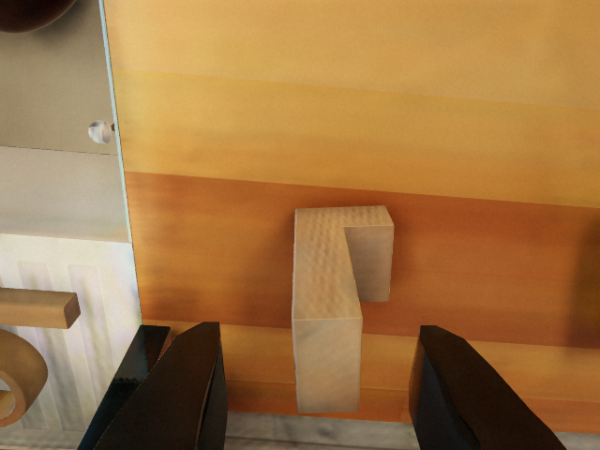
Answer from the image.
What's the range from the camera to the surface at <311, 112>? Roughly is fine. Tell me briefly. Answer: Somewhere near 12 cm.
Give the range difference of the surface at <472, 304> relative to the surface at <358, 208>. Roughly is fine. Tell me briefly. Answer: Roughly 2 cm farther from the camera.
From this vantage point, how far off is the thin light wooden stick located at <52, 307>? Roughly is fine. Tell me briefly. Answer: About 14 cm.
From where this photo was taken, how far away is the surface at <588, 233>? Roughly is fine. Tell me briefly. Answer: It's about 14 cm away.
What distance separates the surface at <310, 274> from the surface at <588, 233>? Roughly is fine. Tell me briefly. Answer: I get 10 cm.
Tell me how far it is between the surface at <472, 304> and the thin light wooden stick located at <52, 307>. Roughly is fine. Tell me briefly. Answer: Roughly 15 cm.
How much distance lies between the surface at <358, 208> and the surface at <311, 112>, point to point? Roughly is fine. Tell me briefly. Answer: About 3 cm, straight-line.
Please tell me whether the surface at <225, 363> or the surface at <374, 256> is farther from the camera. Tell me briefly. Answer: The surface at <225, 363> is farther.
